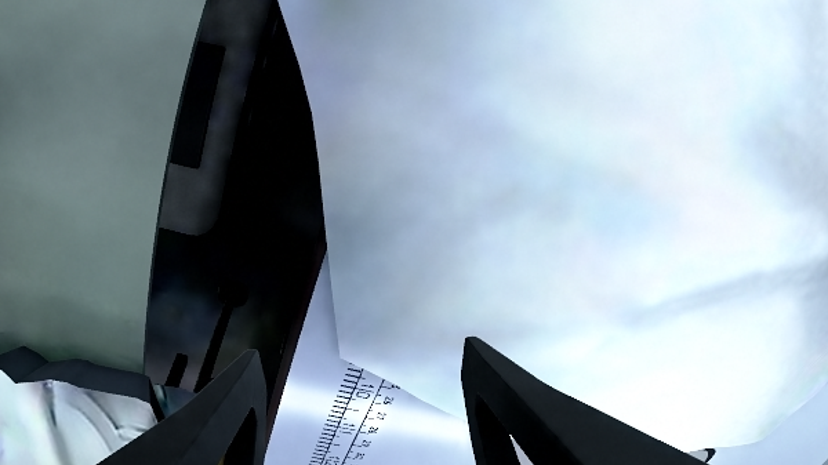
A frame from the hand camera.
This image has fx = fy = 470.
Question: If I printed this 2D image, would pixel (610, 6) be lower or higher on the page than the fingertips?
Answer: Pixel (610, 6) is higher in the 2D image.

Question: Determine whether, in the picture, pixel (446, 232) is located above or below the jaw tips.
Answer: In the picture, pixel (446, 232) is above the jaw tips.

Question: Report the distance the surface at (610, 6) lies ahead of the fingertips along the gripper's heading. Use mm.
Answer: 42 millimeters from the fingertips.

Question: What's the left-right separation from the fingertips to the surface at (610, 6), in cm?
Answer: Probably 7.4 centimeters right.

